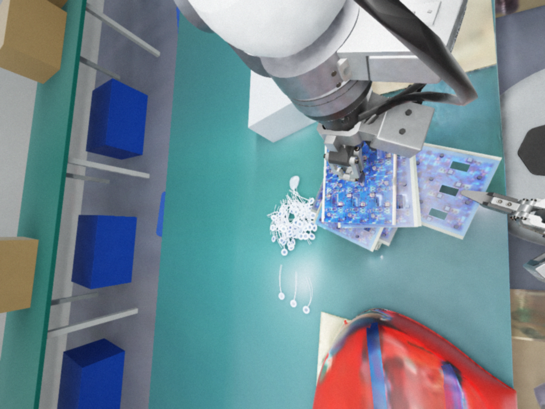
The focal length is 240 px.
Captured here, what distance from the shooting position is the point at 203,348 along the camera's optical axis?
0.773 m

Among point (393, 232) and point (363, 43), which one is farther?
point (393, 232)

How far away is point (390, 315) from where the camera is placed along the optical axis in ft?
1.551

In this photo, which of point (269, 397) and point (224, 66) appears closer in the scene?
point (269, 397)

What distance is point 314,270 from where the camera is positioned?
59.7 cm

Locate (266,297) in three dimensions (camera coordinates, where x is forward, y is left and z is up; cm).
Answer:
(66.4, 1.7, -26.0)

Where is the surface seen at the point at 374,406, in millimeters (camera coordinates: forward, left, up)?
(398, -171, -337)

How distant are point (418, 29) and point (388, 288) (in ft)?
1.760

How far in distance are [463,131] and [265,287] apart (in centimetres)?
58.0

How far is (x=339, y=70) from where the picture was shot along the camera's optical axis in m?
0.161

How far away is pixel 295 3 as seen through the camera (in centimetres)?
11.1

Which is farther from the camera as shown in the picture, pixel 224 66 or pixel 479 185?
pixel 224 66

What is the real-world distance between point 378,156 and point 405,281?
0.267m

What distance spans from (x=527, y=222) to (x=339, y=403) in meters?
0.435

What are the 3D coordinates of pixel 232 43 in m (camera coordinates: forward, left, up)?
(0.142, 0.024, 0.096)

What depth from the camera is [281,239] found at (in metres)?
0.643

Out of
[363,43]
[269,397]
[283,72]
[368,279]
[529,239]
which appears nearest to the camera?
[363,43]

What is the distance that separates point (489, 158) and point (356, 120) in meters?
0.259

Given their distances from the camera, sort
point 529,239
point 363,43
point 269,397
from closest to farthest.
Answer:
point 363,43
point 269,397
point 529,239

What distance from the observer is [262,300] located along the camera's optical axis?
2.199ft

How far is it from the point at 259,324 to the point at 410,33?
716mm

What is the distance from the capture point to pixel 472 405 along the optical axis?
0.346 meters

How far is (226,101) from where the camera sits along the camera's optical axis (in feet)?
2.707
